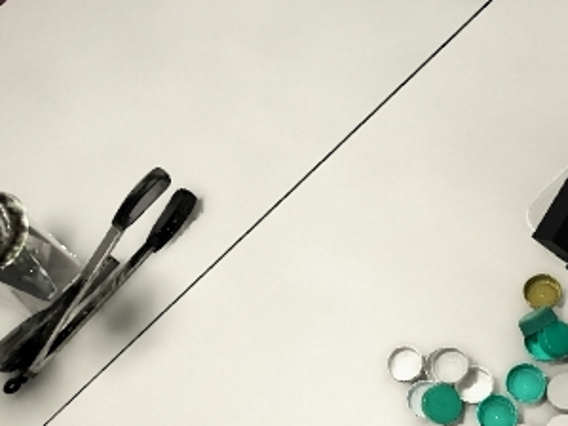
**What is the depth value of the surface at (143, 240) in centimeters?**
105.1 cm

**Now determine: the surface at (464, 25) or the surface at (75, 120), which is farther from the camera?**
The surface at (75, 120)

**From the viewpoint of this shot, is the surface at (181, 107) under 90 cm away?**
No

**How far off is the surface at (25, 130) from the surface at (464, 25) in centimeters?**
69.4 cm

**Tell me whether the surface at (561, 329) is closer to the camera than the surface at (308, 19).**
Yes

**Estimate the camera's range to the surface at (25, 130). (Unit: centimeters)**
125.0 cm

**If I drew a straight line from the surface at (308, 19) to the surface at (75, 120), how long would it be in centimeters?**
39.2 cm

